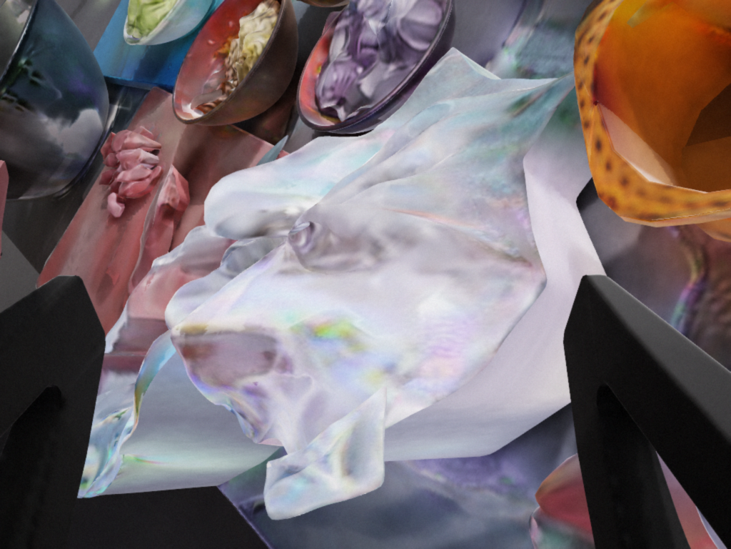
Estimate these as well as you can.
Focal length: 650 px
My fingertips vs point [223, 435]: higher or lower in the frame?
higher
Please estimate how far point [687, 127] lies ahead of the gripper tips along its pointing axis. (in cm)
about 24.7 cm
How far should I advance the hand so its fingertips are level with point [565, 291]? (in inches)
about 6.5 in
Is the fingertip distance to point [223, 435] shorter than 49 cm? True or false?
true
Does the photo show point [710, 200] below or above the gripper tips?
above
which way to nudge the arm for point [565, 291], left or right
right
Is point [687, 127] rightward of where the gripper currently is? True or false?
true
